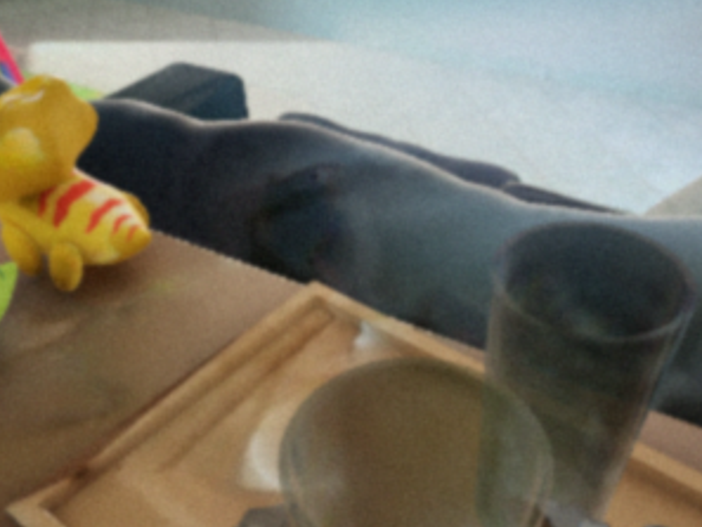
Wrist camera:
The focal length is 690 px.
(1) How much deeper does the spot at x=55, y=114 sit in the image than the spot at x=159, y=426?
A: 5 centimeters B: 18 centimeters C: 9 centimeters D: 36 centimeters
Solution: C: 9 centimeters
(2) How much deeper does the spot at x=369, y=353 sit in the image than the spot at x=117, y=504?
A: 13 centimeters B: 3 centimeters C: 5 centimeters D: 8 centimeters
Solution: D: 8 centimeters
(3) Give me the direct distance from the spot at x=369, y=353 to the spot at x=117, y=504.
A: 17 centimeters B: 9 centimeters C: 30 centimeters D: 54 centimeters
Solution: A: 17 centimeters
